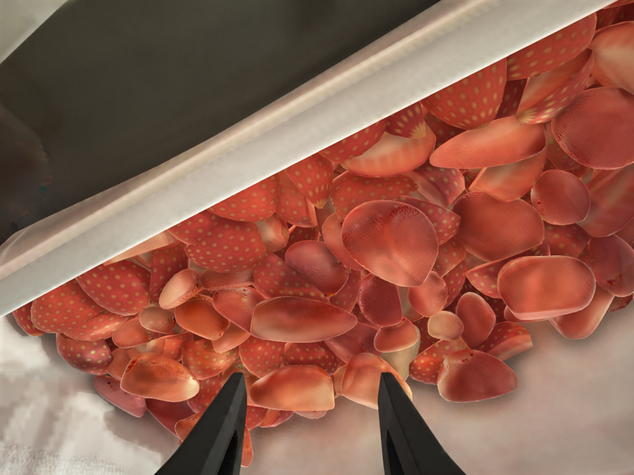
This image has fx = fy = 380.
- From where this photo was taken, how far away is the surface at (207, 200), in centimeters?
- 7.2cm
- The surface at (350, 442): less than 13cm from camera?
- no
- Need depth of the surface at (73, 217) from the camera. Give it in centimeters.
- 14.1cm
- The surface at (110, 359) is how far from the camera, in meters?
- 0.169m
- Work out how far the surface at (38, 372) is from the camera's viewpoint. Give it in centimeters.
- 16.1cm
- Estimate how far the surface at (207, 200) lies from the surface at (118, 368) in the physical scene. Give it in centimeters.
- 13.5cm
